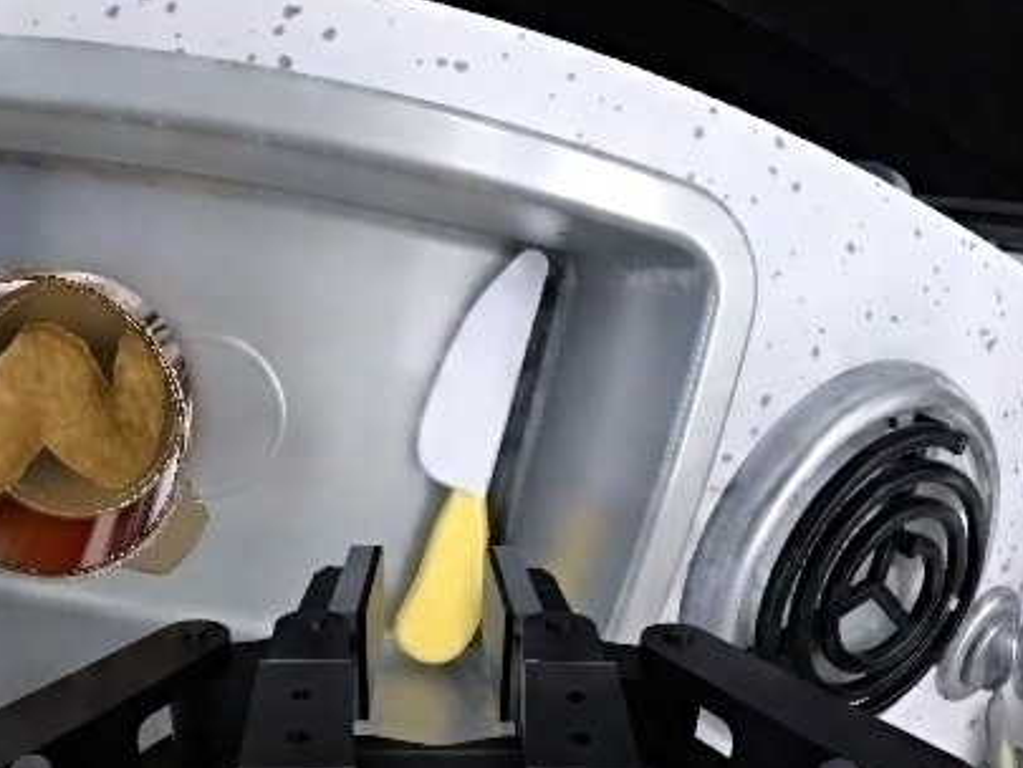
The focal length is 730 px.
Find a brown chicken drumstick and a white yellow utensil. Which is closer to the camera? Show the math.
Brown chicken drumstick: at (39, 377), depth ~ 17.8 cm
White yellow utensil: at (483, 377), depth ~ 22.0 cm
Depths: 17.8 < 22.0
Answer: brown chicken drumstick
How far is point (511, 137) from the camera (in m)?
0.142
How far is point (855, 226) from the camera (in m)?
0.167
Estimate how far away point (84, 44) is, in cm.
12.0
